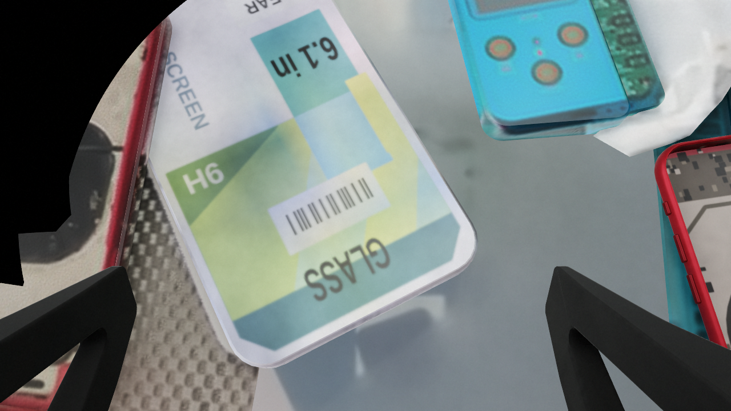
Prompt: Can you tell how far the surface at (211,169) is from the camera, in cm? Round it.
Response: 20 cm, roughly.

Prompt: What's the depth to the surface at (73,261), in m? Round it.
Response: The camera is 0.19 m from the surface at (73,261).

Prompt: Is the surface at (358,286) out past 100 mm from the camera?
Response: yes

